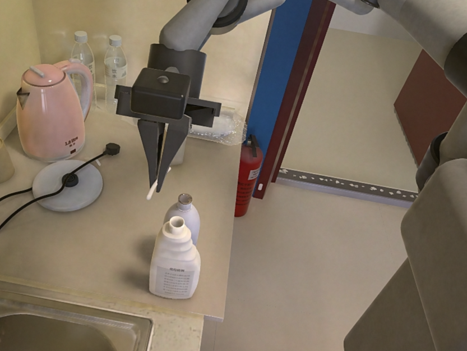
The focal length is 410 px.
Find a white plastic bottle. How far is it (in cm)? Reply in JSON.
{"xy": [168, 264], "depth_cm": 70.1}
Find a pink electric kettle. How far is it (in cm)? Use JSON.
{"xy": [40, 108], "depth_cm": 91.8}
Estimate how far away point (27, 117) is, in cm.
93.2
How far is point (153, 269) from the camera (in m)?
0.723
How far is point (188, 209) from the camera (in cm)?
71.7
